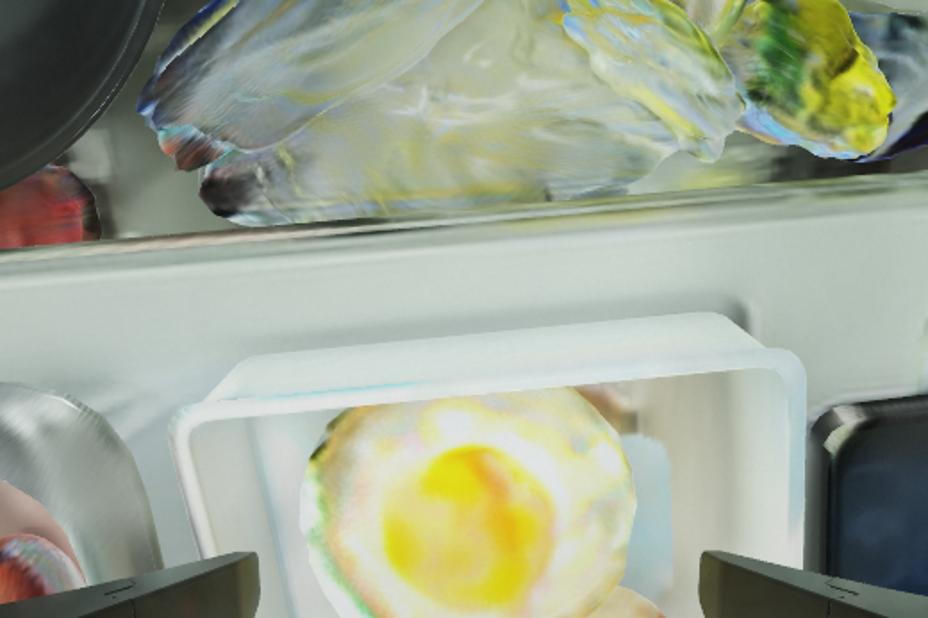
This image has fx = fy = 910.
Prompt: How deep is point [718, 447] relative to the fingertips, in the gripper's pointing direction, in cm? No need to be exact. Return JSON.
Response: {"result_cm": 6}

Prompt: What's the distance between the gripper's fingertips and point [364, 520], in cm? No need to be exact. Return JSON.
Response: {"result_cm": 5}

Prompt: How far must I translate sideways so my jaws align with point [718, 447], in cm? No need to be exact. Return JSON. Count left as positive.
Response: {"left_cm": -6}

